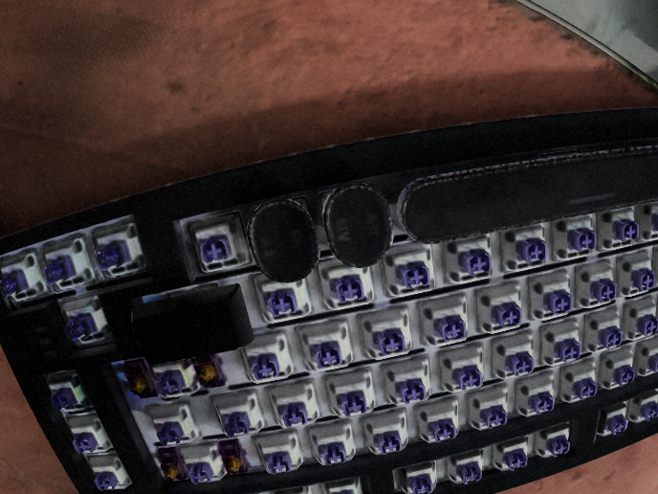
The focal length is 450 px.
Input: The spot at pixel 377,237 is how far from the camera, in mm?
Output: 113 mm.
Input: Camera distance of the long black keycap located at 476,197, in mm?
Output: 112 mm.
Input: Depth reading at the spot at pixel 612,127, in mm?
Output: 120 mm.
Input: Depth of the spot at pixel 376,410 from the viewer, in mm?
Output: 145 mm.
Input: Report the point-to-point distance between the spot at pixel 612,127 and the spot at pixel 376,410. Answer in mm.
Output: 121 mm.
